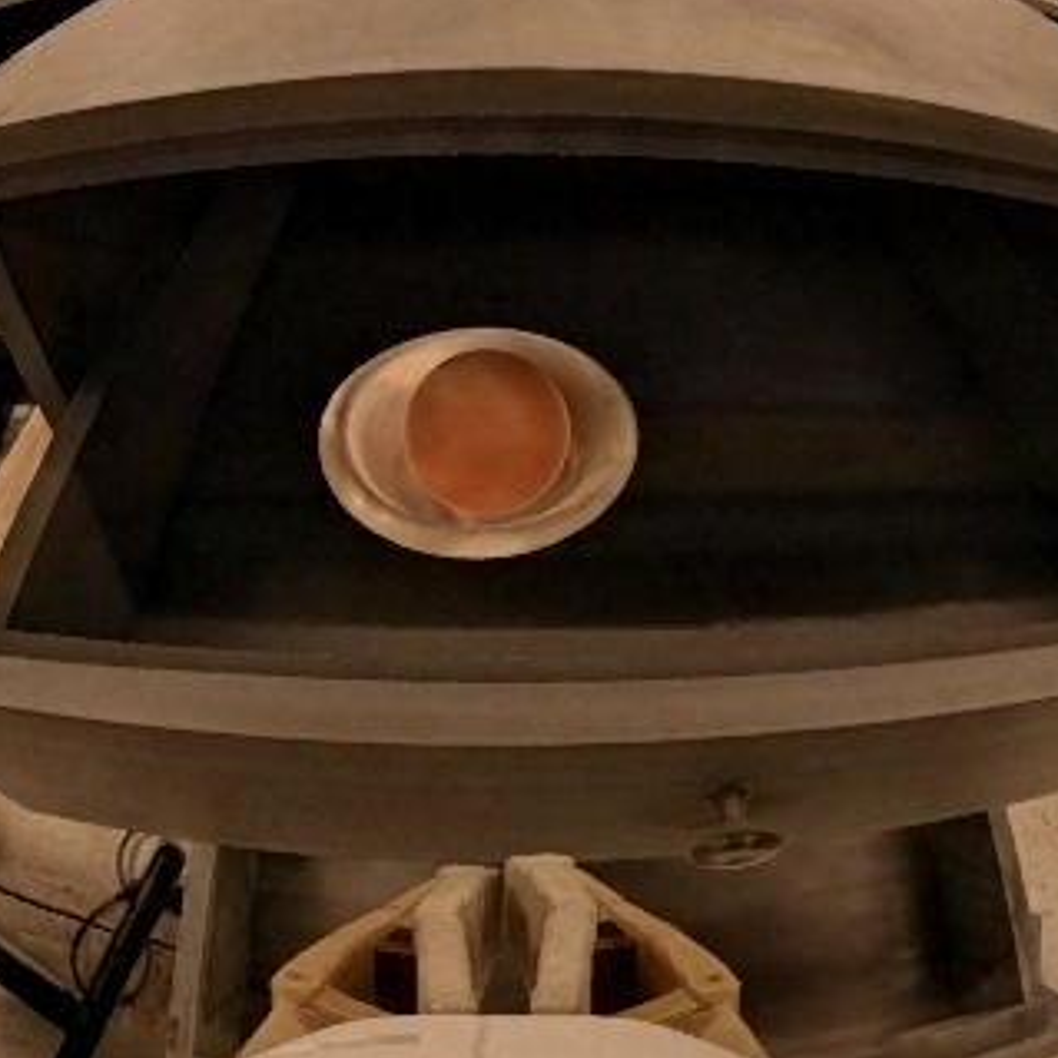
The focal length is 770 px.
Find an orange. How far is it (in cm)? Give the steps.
Pixel: (479, 432)
Edges: (404, 431), (569, 431)
Size in the image = 569 - 404 = 165 px
Physical size ~ 7.4 cm
Depth = focal length * physical size / size in the image = 770 * 7.4 / 165 = 34.5 cm
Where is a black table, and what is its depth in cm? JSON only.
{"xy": [157, 893], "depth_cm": 69.0}
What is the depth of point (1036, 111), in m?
0.218
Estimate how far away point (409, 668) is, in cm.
22.5
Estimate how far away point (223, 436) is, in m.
0.416
